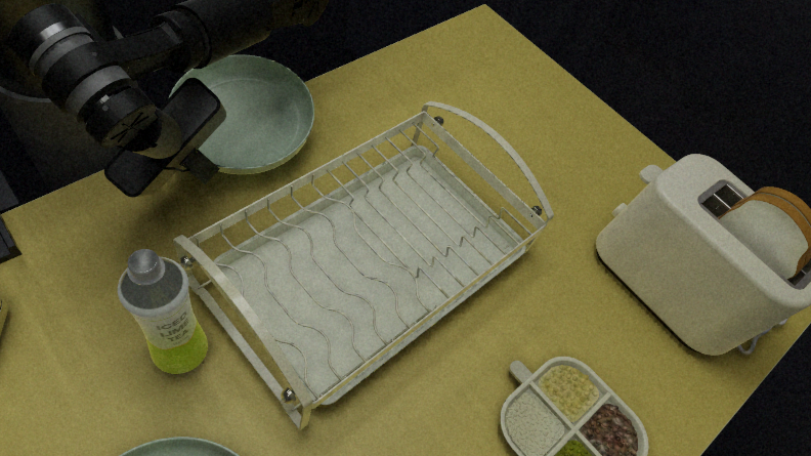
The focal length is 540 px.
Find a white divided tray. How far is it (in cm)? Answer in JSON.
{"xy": [542, 423], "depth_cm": 63.9}
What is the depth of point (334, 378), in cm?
63.6
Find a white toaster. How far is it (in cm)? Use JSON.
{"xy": [740, 304], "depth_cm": 64.0}
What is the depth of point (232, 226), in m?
0.728
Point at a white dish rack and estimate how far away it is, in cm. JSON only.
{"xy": [220, 283], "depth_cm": 53.8}
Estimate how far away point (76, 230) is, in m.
0.690
